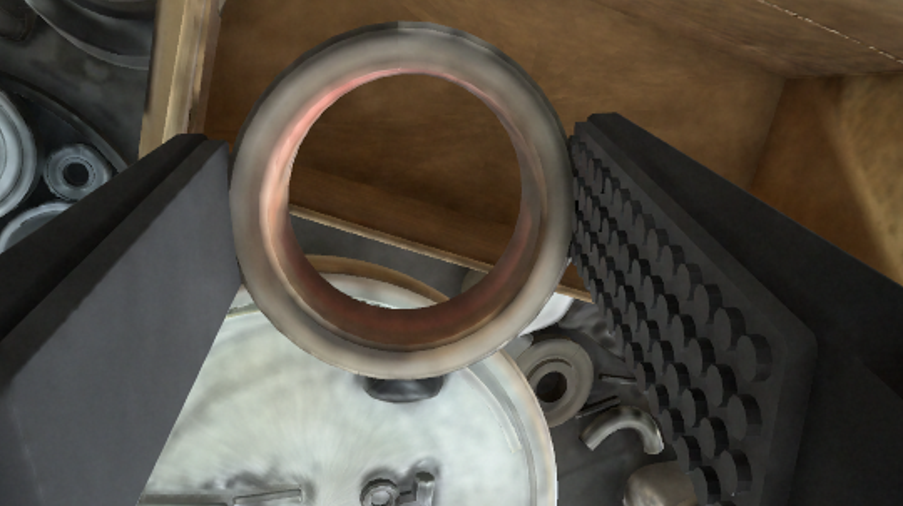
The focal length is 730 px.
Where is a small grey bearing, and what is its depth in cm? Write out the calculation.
Location: (91, 161)
Opposite edges: (47, 187), (100, 152)
Span in pixels = sqrt((100 - 47)^2 + (187 - 152)^2) = 64 px
True span ≈ 1.9 cm
Distance = focal length * true span / span in pixels = 730 * 1.9 / 64 = 21.7 cm
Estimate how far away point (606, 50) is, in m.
0.25
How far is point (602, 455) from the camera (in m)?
0.31
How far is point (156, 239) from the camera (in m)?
0.07
